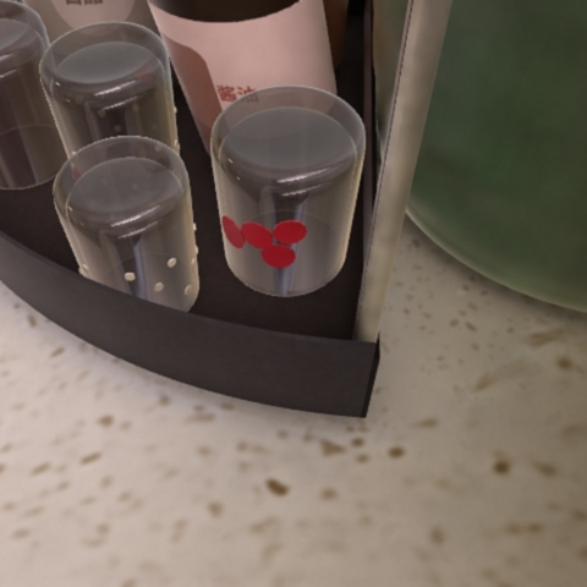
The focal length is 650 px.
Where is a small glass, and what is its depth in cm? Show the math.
Location: (274, 243)
Endpoints: (287, 85), (287, 295)
Apparent size = 295 − 85 = 210 px
Real size ≈ 7.9 cm
Distance from the camera = focal length × real size ÷ apparent size = 650 × 7.9 ÷ 210 = 24.5 cm
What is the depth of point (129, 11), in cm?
30.0
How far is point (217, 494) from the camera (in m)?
0.225
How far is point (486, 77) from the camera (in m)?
0.178
